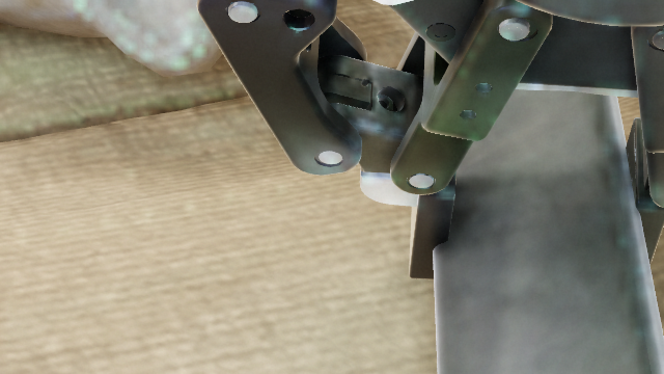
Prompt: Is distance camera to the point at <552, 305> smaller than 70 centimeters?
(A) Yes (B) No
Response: A

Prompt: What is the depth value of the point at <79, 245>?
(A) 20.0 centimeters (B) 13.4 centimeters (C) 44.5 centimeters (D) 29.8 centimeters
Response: C

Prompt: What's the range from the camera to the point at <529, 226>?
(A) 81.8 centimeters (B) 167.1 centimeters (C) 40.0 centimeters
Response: C

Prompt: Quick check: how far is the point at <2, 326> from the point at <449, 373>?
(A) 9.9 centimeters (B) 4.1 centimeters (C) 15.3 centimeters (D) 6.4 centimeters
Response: A

